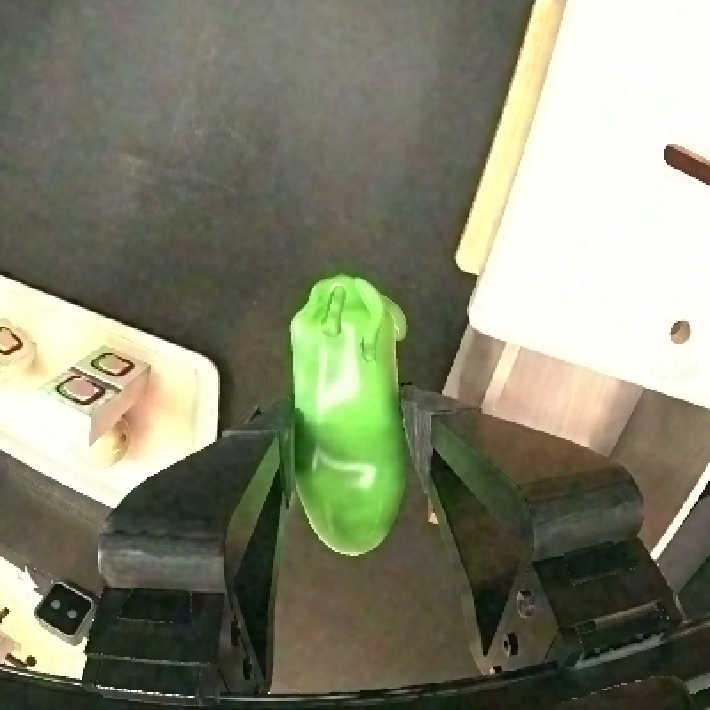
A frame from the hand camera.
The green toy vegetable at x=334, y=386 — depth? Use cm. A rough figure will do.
about 13 centimetres
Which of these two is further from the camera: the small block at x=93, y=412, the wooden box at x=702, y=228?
the small block
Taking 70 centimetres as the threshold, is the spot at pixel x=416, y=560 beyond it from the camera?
no
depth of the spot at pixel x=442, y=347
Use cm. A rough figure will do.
about 28 centimetres
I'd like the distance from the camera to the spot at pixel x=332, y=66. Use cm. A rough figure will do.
about 24 centimetres
